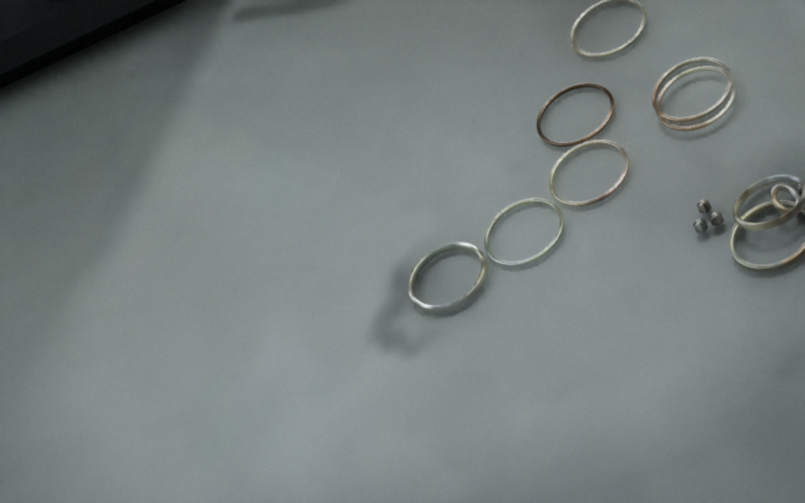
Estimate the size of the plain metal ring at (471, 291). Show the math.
True span ≈ 2.0 cm
Edges: (418, 306), (477, 248)
Span in pixels = √((477 − 418)² + (306 − 248)²) = 83 px
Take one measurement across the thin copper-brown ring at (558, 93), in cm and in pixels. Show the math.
True span ≈ 2.0 cm
Edges: (538, 133), (612, 96)
Span in pixels = √((612 − 538)² + (133 − 96)²) = 83 px
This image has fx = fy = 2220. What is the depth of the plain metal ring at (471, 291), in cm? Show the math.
Distance = focal length × true span ÷ span in pixels = 2220 × 2.0 ÷ 83 = 53.5 cm
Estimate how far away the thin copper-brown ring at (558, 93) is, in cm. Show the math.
Distance = focal length × true span ÷ span in pixels = 2220 × 2.0 ÷ 83 = 53.5 cm
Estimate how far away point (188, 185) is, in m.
0.582
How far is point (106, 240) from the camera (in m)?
0.581
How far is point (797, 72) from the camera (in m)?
0.514
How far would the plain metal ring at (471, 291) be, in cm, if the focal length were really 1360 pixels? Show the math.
Distance = focal length × true span ÷ span in pixels = 1360 × 2.0 ÷ 83 = 32.8 cm
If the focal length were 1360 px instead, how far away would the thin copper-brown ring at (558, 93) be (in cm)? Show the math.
Distance = focal length × true span ÷ span in pixels = 1360 × 2.0 ÷ 83 = 32.8 cm
